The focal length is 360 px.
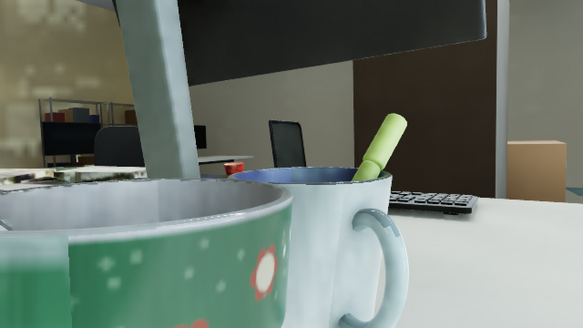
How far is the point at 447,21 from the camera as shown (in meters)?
0.274

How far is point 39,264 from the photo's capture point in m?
0.082

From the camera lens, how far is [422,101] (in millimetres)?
1526

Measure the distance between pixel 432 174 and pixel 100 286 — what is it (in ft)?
5.165

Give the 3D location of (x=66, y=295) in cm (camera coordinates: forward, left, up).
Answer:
(8.4, 5.2, -3.0)

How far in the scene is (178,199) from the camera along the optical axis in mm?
209

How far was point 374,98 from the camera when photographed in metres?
1.638

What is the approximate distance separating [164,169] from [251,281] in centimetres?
24.5

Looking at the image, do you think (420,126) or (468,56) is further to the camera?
(420,126)

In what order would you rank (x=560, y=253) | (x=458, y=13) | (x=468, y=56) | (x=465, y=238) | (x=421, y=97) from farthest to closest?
1. (x=421, y=97)
2. (x=468, y=56)
3. (x=465, y=238)
4. (x=560, y=253)
5. (x=458, y=13)

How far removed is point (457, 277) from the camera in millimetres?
304

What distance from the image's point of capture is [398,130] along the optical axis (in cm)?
24.6

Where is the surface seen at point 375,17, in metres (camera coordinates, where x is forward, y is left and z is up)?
(0.307, -0.071, 0.124)

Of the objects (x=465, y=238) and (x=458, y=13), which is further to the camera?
(x=465, y=238)

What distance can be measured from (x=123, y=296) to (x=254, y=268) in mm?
37

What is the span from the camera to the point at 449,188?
58.68 inches

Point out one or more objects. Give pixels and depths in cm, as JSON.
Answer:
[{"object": "highlighter", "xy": [394, 128], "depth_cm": 24.6}, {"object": "keyboard", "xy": [424, 202], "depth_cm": 55.2}]

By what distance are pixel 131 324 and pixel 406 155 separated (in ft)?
5.203
